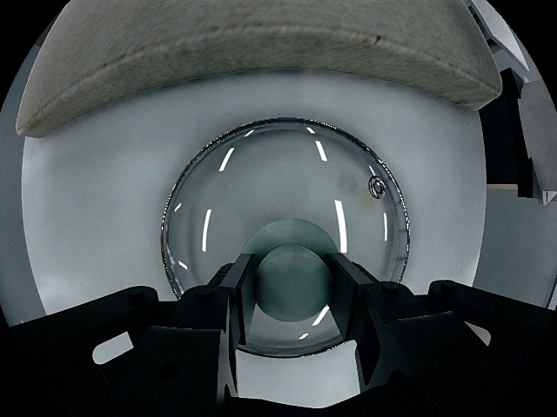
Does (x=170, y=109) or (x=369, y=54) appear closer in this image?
(x=369, y=54)

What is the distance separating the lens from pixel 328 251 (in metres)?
0.092

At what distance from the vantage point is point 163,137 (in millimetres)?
119

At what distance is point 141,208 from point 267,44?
13.4 cm

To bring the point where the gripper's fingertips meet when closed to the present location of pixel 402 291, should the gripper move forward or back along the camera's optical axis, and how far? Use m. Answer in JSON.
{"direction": "back", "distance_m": 0.041}

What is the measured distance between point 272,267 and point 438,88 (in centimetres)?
16.6

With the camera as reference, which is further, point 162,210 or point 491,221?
point 491,221

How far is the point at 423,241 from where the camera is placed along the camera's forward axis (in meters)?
0.125

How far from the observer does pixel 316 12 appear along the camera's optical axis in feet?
0.227

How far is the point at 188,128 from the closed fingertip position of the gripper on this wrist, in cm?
11.2

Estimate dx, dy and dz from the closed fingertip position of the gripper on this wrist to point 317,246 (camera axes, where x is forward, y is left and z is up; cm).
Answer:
(0.7, -1.2, 1.3)

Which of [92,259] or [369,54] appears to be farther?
[92,259]

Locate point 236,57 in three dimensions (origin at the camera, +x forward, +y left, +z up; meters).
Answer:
(0.094, 0.025, 0.089)

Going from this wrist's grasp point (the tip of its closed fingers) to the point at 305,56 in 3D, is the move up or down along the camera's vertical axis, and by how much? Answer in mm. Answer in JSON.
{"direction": "up", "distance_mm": 120}

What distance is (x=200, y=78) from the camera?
0.115 m

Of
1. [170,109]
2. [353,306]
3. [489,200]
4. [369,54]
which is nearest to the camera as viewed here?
[353,306]

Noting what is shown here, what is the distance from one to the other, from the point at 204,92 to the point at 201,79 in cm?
1.2

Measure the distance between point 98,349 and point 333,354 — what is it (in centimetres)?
28.4

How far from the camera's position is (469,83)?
0.253ft

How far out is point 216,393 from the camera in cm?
1.4

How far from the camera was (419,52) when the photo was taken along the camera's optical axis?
0.072 meters

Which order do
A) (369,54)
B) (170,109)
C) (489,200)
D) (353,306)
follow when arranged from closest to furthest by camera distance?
1. (353,306)
2. (369,54)
3. (170,109)
4. (489,200)

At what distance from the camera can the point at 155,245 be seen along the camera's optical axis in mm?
126

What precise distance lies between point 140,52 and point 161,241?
0.116 meters

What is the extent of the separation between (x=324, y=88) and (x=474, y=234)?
0.184m

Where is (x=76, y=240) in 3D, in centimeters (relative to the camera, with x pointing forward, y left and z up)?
(12.7, 19.9, -3.1)

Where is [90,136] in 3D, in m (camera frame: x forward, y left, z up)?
(0.118, 0.168, 0.064)
